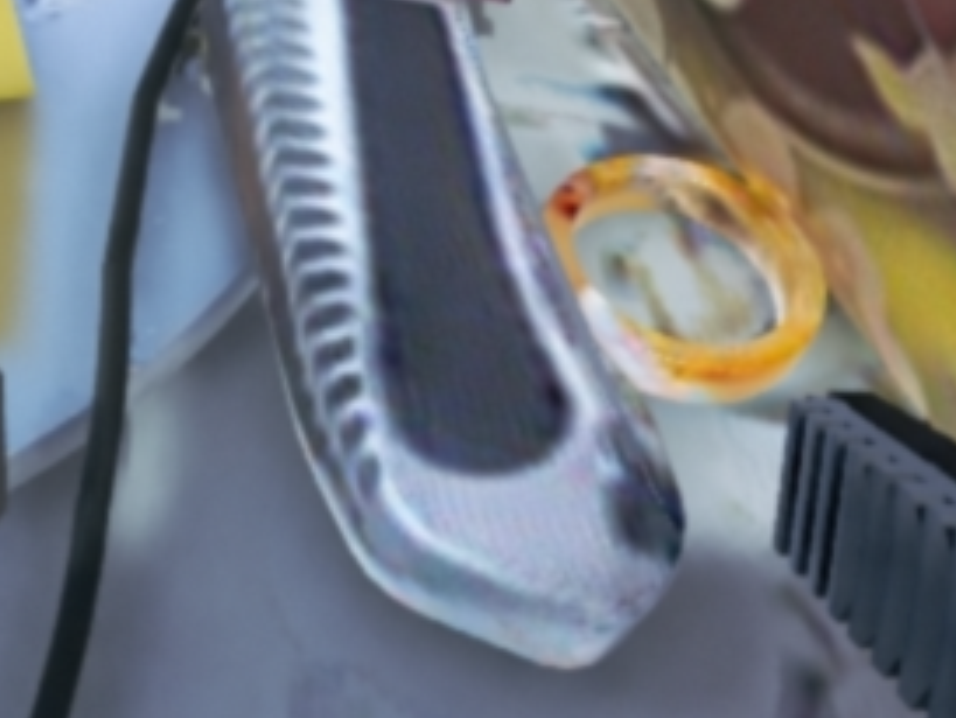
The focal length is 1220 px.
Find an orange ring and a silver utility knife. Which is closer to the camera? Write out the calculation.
Orange ring: pixel (667, 176), depth ≈ 20.0 cm
Silver utility knife: pixel (393, 211), depth ≈ 16.3 cm
Compare the depths: 16.3 < 20.0
Answer: silver utility knife
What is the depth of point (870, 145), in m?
0.176
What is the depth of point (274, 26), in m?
0.179
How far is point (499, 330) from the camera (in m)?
0.155
